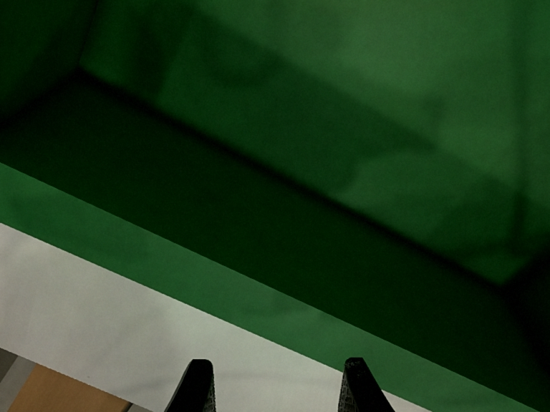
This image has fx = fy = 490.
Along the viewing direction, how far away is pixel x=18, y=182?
Maybe 15 centimetres.
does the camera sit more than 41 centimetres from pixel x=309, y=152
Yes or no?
no
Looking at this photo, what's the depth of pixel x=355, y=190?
I'd say 22 centimetres.
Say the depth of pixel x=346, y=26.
Looks like 19 centimetres.
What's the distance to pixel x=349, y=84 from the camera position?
Close to 20 centimetres.
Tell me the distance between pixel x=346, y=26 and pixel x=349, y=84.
Somewhere around 2 centimetres.
